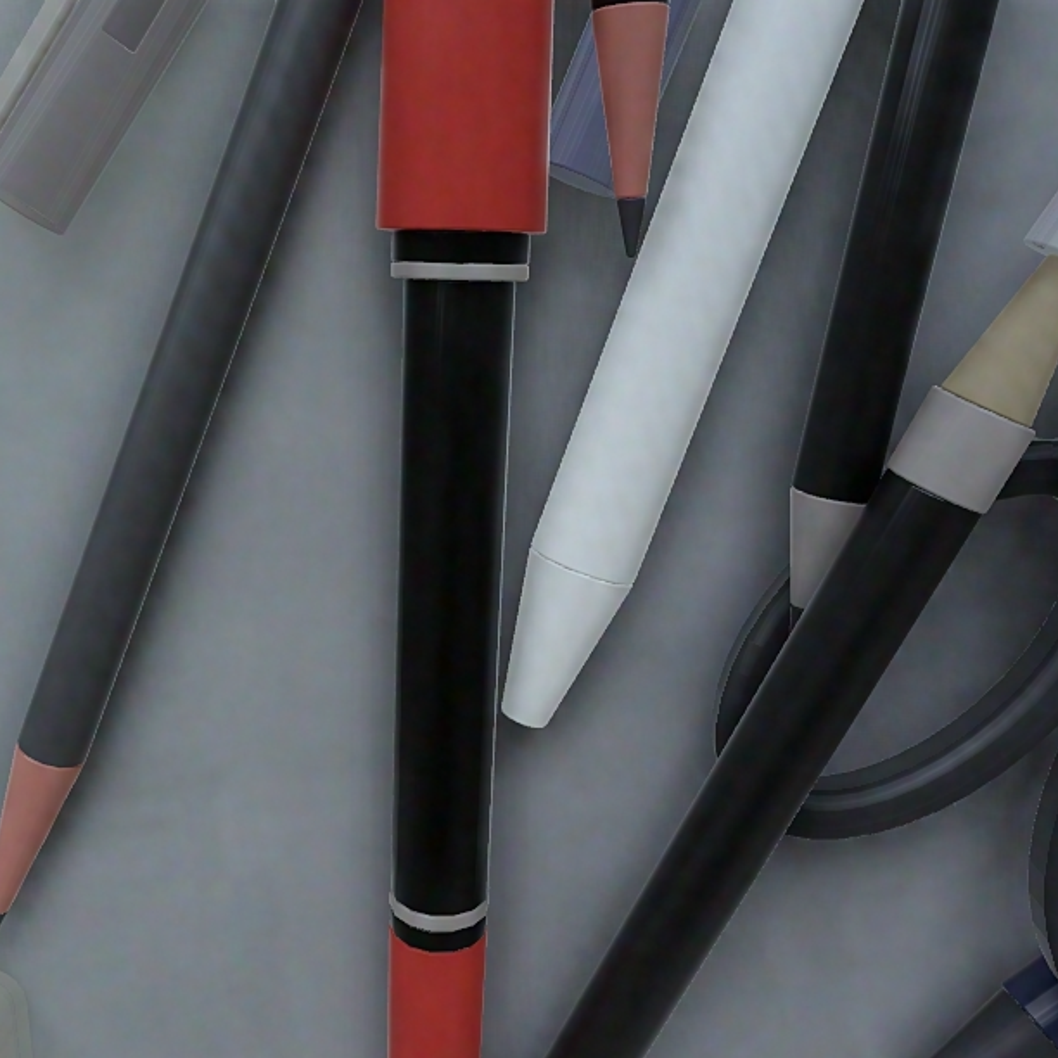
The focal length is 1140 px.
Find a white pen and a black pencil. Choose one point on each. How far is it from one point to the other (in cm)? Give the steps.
White pen: pixel (673, 339), depth ≈ 10.7 cm
Black pencil: pixel (638, 26), depth ≈ 9.7 cm
Gap in the image plane ≈ 2.5 cm
Depth gap = 10.7 - 9.7 = 1.0 cm
Distance = √(gap in the image plane² + depth gap²) = √(2.5² + 1.0²) = 2.7 cm
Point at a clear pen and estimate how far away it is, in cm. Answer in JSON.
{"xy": [114, 44], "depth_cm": 10.1}
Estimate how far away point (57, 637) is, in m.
0.116
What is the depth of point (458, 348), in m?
0.104
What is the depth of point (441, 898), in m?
0.118
